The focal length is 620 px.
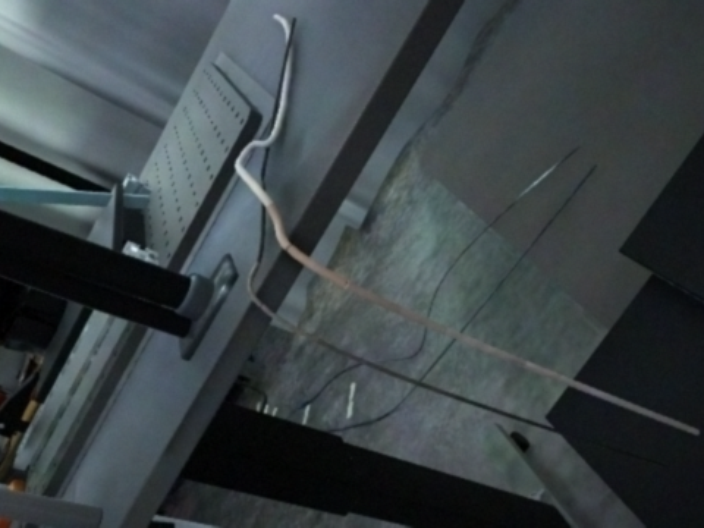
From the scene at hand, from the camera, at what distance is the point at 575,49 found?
1788mm

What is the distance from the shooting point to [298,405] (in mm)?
2250

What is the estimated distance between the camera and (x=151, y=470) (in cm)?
38.7

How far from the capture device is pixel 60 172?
84.8 centimetres

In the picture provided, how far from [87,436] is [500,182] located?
1498 millimetres

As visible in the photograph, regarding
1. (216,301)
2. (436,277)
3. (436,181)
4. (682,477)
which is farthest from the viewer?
(436,181)

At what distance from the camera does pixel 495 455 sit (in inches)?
52.86

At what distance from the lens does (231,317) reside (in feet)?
1.236

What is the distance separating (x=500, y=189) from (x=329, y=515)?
1.100 m

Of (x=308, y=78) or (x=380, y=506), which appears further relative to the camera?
(x=380, y=506)

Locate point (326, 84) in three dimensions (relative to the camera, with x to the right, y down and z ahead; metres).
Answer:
(-0.017, -0.116, 0.399)

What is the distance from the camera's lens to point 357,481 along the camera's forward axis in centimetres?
85.1

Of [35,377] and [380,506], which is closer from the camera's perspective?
[35,377]

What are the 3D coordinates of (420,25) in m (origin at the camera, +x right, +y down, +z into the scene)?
(0.036, -0.125, 0.324)

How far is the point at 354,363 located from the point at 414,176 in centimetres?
70.2

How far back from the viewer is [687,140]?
4.464 feet

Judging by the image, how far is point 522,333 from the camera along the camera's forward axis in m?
1.527

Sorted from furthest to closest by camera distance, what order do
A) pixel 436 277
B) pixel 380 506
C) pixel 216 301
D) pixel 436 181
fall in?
pixel 436 181, pixel 436 277, pixel 380 506, pixel 216 301

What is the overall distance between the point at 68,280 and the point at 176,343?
99mm

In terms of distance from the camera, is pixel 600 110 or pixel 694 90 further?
pixel 600 110

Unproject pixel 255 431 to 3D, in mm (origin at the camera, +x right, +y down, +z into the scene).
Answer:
(-128, 223, 822)

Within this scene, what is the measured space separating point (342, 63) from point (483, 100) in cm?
179.0

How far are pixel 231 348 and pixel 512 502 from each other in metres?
0.878
